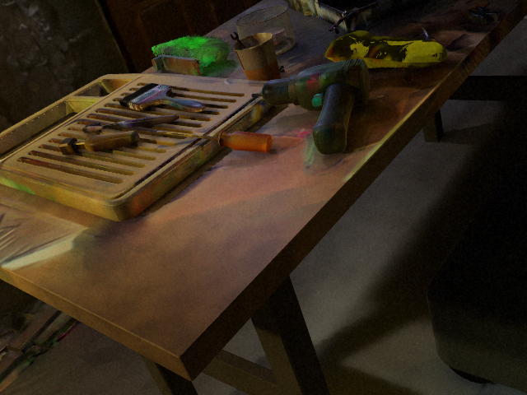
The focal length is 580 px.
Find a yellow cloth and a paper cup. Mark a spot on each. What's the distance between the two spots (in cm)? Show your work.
Yellow cloth: pixel (380, 49), depth: about 89.1 cm
Paper cup: pixel (258, 55), depth: about 98.7 cm
Offset in the image plane: about 19.0 cm
Depth offset = 98.7 - 89.1 = 9.6 cm
Straight-line distance = sqrt(offset in the image plane^2 + depth offset^2) = sqrt(19.0^2 + 9.6^2) = 21.3 cm
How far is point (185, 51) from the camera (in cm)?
122.7
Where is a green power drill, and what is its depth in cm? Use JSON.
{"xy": [330, 81], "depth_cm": 82.8}
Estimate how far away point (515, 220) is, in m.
1.340
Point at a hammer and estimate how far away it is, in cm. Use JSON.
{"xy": [104, 140], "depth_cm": 89.0}
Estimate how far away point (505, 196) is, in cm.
142.7
